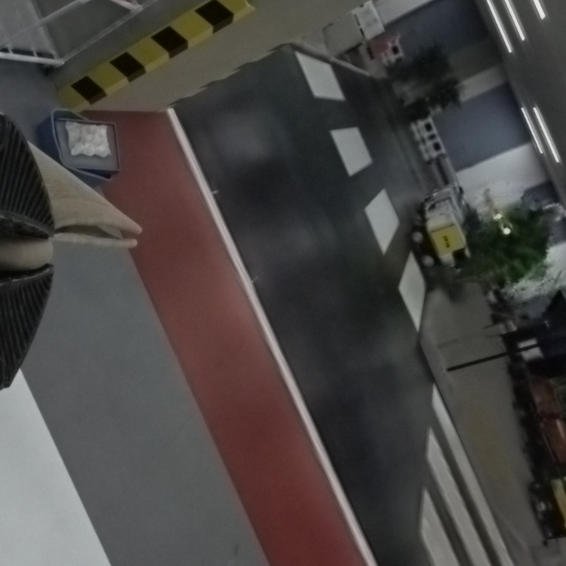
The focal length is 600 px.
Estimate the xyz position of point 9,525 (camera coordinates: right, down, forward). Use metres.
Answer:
(-0.236, 0.205, 0.532)

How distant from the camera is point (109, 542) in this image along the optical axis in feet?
5.620

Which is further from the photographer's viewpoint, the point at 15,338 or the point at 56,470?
the point at 56,470

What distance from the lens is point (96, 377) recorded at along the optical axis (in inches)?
73.48

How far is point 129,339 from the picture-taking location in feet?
6.810

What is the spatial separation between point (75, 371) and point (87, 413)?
12.4 cm

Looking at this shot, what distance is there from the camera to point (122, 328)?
6.762 ft

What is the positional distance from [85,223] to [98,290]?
1866mm

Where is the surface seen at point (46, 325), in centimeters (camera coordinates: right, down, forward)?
(-69.1, 12.1, 174.1)

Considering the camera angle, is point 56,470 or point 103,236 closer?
point 103,236

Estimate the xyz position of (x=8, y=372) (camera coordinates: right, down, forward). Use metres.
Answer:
(-0.072, 0.023, 0.159)

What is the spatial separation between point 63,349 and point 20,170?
1.728m

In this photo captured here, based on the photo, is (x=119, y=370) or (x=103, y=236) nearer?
(x=103, y=236)

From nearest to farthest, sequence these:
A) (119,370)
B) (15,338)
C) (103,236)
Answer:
(15,338), (103,236), (119,370)

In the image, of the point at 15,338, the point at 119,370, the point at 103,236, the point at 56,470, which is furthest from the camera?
the point at 119,370

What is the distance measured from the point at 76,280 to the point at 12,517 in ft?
4.813

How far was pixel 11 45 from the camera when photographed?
185.2 centimetres

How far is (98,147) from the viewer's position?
2045mm

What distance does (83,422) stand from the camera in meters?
1.760

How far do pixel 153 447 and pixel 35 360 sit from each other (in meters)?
0.540

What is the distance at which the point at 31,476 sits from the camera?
566 mm

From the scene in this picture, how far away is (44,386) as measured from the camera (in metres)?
1.666

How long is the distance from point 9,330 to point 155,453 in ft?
6.441
